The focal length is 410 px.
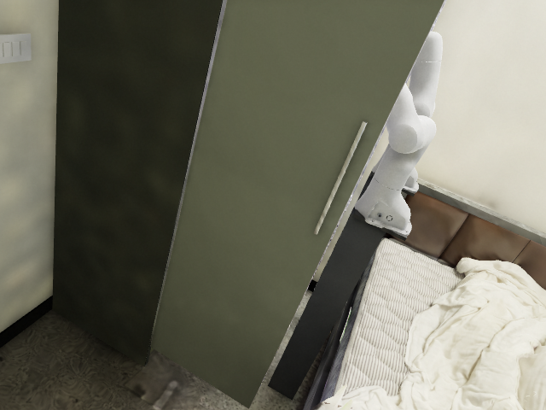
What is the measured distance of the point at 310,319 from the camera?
71.15 inches

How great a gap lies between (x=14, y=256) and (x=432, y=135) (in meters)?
1.697

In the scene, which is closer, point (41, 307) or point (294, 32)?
point (294, 32)

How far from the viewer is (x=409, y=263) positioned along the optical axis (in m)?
2.195

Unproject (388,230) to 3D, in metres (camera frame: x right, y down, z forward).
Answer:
(0.415, 0.091, 1.488)

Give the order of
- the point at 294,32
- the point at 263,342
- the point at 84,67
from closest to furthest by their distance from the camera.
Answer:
the point at 294,32, the point at 84,67, the point at 263,342

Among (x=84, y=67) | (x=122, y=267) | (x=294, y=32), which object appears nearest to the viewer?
(x=294, y=32)

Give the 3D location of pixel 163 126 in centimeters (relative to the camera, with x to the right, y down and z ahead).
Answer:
(-36.9, -26.2, 136.4)

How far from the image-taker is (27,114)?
141.4 cm

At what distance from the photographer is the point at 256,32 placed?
113.5 cm

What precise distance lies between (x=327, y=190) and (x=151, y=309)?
1005 millimetres

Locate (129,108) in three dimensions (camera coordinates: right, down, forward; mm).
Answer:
(-492, -331, 1383)

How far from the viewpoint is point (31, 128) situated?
1459 millimetres

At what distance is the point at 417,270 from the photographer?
215.5 cm

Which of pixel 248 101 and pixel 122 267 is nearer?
pixel 248 101

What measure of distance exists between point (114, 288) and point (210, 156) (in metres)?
0.856

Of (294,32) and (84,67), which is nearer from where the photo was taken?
(294,32)

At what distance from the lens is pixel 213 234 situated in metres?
1.479

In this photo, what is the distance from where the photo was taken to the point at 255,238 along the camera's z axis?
1415 mm

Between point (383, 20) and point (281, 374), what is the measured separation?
5.393 feet

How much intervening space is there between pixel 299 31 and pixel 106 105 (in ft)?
2.420

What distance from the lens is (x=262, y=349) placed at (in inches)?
63.70

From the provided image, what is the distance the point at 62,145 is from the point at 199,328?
0.918 meters
